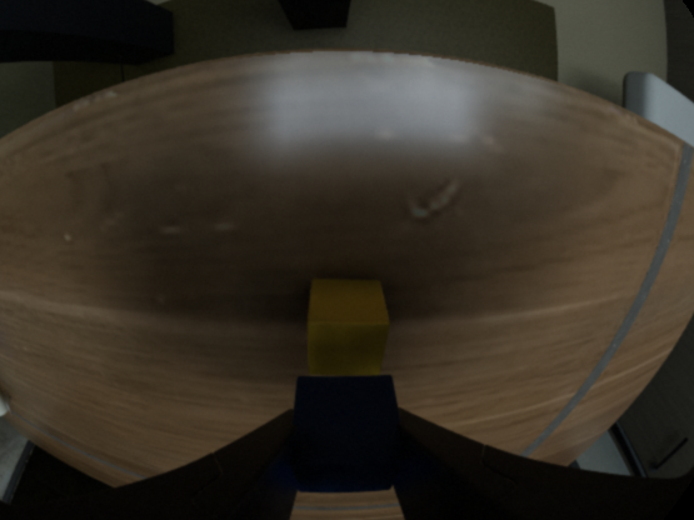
**What's the remaining forward stroke to the yellow block near (x=344, y=341) in cm?**
2.3

**Homework: given the wrist camera view, must the robot's hand move up or down to point directly at the yellow block near (x=344, y=341)?**
up

